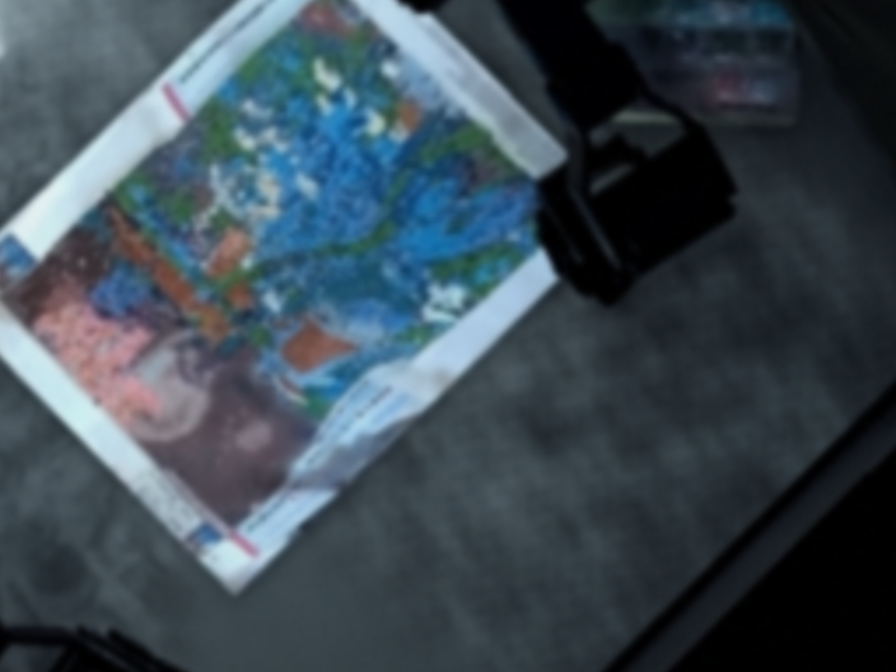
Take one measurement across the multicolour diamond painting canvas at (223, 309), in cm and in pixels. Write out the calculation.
Real span ≈ 38.6 cm
Edges: (86, 444), (475, 62)
Apparent span = √((475 − 86)² + (444 − 62)²) = 545 px
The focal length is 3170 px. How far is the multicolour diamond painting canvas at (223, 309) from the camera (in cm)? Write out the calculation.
Distance from the camera = focal length × real span / apparent span = 3170 × 38.6 / 545 = 224.5 cm
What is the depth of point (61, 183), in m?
2.244
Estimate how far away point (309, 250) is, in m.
2.242
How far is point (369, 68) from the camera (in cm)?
225.1
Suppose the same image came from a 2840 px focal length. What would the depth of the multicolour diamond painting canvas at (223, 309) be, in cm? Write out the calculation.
Distance from the camera = focal length × real span / apparent span = 2840 × 38.6 / 545 = 201.1 cm
